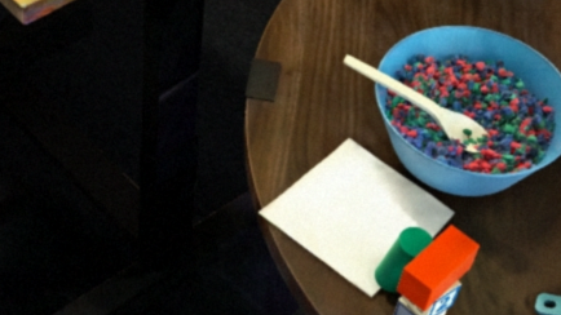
(1) What length does the red block seen at (450, 253) have?
Solution: 6.5 cm
(2) Which one is closer up, the red block seen at (450, 253) or the spoon seen at (454, 120)?
Solution: The red block
(3) Report the depth value at the white paper seen at (343, 202).
Solution: 96.1 cm
(4) At what distance from the camera does the blue bowl seen at (475, 47) appear?
Solution: 101.6 cm
